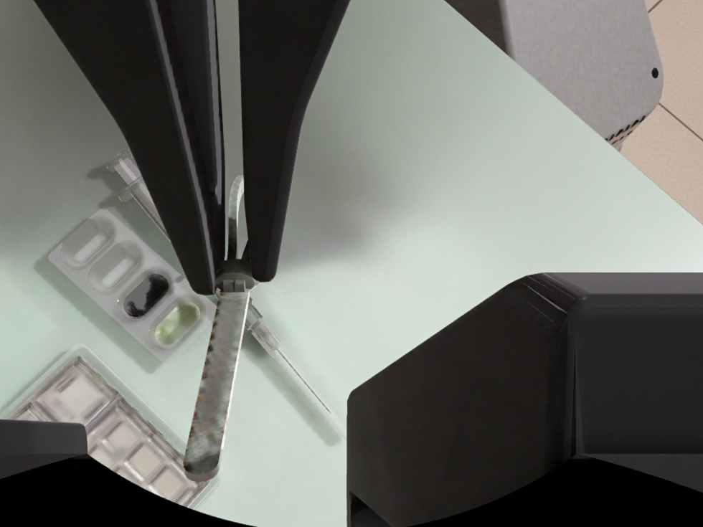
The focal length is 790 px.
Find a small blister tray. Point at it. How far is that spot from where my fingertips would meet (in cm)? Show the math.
Where the fingertips would meet: pixel (218, 466), depth ≈ 9.5 cm
Small blister tray: pixel (88, 262), depth ≈ 31.5 cm
Forward = object depth − fingertip depth = 31.5 − 9.5 = 22.0 cm
Right of the fingertips ≈ -8.4 cm
Down from the fingertips ≈ -1.8 cm
Distance = √(forward² + right² + down²) = √(22.0² + (-8.4)² + (-1.8)²) = 23.6 cm
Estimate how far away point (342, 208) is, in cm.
34.4
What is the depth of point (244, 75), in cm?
9.8
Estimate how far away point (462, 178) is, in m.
0.357
